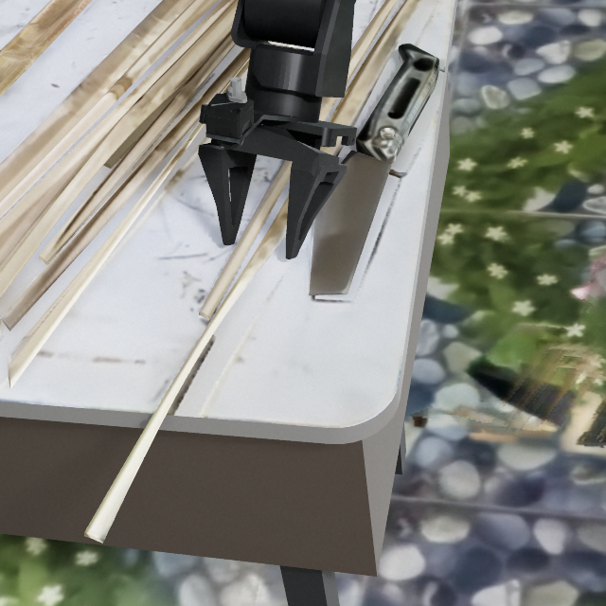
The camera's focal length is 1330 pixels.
Operator: How far is the small knife @ (365, 188) from the spot at (50, 117)? (in centimeters) Leave out the unit.
Robot: 28.5
Operator: What's the distance to the spot at (152, 73) from the camera position? (in centimeters) Leave out the unit.
Robot: 115.2
Operator: the slat @ (82, 217) vs the spot at (182, 0), which is further away
Robot: spot at (182, 0)
Operator: What's the as-the-crow-flies distance from the long thin rod @ (112, 508) to the slat @ (82, 217)? (in centimeters) Leave out the unit.
Robot: 27.5
Operator: Report the depth value at the small knife @ (365, 188). (in centimeters) Leave out the unit.
Robot: 102.3
Operator: How far away does the spot at (30, 166) sit from the point where this was shot? (in centimeters) Leave out the unit.
Robot: 108.6
Operator: Please give distance of the spot at (30, 166) from the spot at (20, 71). (in centimeters) Leave out the unit.
Robot: 12.6
